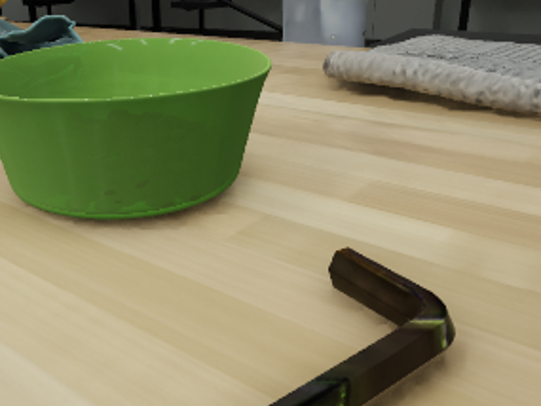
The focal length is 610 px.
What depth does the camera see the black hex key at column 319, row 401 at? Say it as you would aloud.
one hundred twenty-two millimetres
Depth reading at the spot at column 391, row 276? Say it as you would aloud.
one hundred sixty-five millimetres
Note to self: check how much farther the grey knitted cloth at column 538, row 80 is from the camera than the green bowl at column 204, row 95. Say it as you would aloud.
one hundred forty-six millimetres
